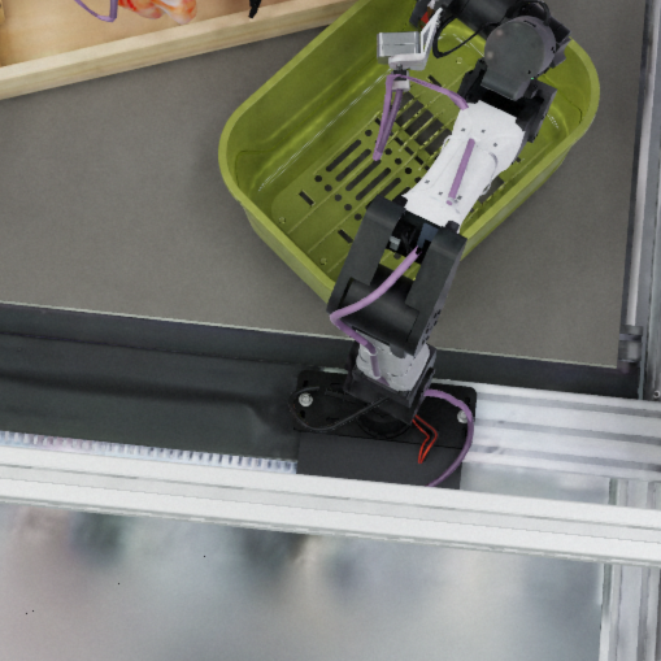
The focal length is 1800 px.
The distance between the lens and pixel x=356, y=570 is 196 centimeters.
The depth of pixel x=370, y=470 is 197 centimeters.
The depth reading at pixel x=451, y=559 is 196 centimeters.
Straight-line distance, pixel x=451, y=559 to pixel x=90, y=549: 40 centimeters.
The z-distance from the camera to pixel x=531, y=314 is 203 centimeters.
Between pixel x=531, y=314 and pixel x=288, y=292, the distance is 28 centimeters.
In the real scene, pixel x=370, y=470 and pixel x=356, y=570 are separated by 11 centimeters, point to point.
